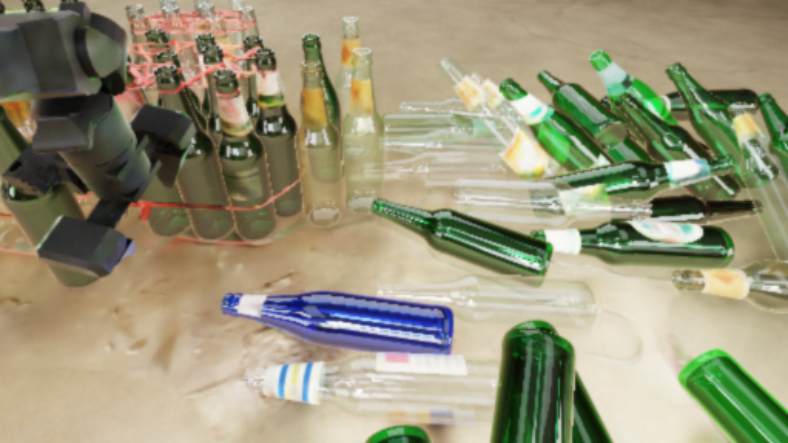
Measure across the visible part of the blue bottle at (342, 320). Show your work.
True size ≈ 27.4 cm
Opposite edges: (220, 304), (453, 335)
Size in the image = √((453 - 220)² + (335 - 304)²) = 235 px
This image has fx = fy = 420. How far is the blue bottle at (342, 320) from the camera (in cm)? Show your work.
Distance from the camera = focal length × true size / size in the image = 420 × 27.4 / 235 = 49.0 cm
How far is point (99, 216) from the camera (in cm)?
39.4
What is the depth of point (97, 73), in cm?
29.3
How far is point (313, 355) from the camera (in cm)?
49.2
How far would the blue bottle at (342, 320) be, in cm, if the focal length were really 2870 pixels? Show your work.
Distance from the camera = focal length × true size / size in the image = 2870 × 27.4 / 235 = 334.6 cm
